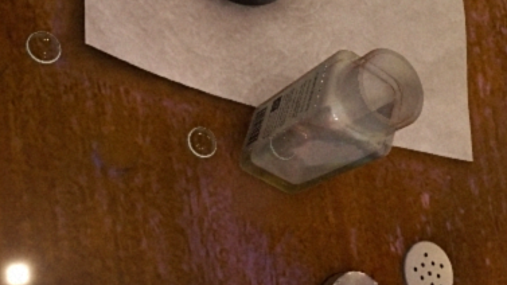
the bottle at [303, 129] span across ... 55 mm
